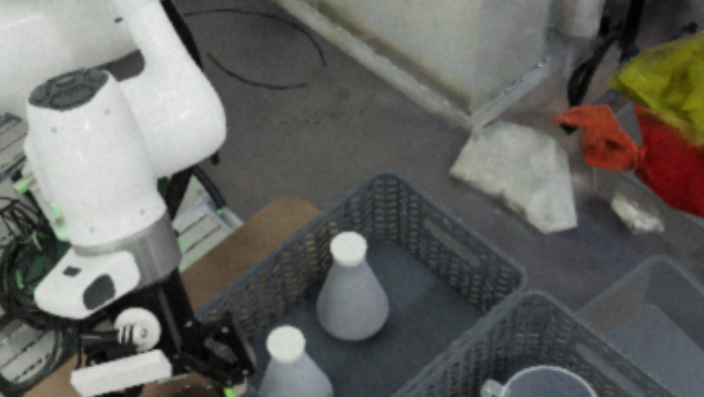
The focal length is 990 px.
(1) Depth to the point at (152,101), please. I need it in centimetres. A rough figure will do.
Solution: 89 centimetres
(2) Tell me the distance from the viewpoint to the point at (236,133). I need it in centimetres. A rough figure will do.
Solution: 255 centimetres
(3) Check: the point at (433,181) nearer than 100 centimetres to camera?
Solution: Nope
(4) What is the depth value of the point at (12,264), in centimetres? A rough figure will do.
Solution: 140 centimetres
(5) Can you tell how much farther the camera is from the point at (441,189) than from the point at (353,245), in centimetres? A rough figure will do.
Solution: 135 centimetres
